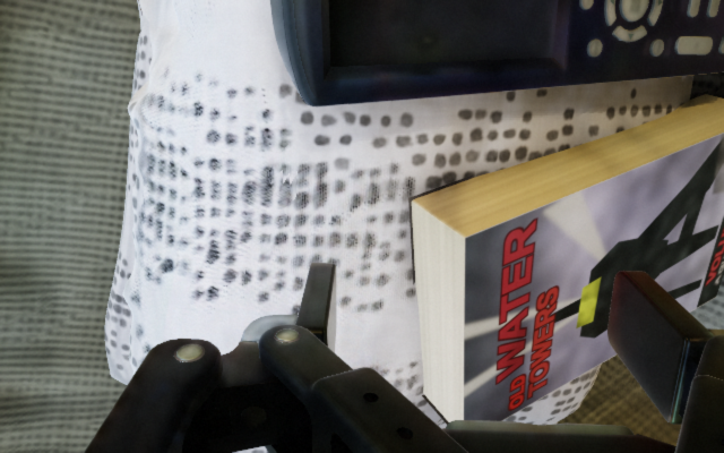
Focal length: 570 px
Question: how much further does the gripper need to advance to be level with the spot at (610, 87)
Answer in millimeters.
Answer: Approx. 97 mm.

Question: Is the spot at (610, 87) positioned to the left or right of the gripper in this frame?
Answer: Right.

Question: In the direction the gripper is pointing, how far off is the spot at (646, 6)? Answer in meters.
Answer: Approx. 0.073 m.

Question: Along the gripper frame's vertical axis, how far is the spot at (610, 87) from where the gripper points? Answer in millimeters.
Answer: Up: 43 mm.

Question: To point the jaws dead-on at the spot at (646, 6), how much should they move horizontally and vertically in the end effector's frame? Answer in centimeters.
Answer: Right: 7.0 cm, up: 7.5 cm.

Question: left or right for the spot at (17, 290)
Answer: Left.

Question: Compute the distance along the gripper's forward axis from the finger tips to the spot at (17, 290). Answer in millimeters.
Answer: Approx. 162 mm.

